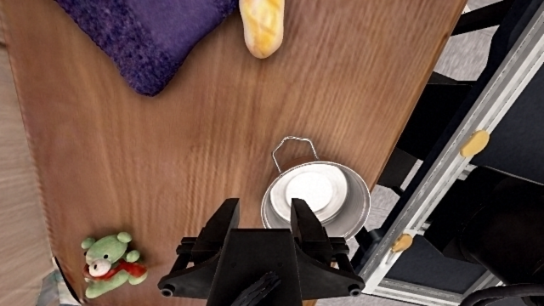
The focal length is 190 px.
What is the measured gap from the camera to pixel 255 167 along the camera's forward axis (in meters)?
0.190

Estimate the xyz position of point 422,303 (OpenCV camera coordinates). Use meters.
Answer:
(0.252, 0.250, 0.316)

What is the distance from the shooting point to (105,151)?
0.181m

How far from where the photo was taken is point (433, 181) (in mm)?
239

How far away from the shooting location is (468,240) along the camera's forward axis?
22.1 cm

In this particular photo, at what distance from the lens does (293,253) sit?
7.1 centimetres

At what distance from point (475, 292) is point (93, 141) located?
39.8 cm

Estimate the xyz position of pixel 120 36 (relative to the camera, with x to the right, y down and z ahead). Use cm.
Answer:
(-10.7, -8.2, 13.4)

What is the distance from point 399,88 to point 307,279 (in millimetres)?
169

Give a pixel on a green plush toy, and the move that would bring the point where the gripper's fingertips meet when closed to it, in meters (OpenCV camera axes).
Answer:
(112,274), offset (-0.158, 0.081, 0.039)

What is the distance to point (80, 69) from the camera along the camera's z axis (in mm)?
155

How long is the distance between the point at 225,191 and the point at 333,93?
0.143m

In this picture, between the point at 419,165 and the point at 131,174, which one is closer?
the point at 131,174

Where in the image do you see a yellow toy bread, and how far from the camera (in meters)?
(262,45), 0.132 meters

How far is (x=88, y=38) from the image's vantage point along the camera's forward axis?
0.148m

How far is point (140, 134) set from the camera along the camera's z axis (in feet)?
0.577

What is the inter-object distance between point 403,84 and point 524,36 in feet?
0.500

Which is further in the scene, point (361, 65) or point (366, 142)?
point (366, 142)
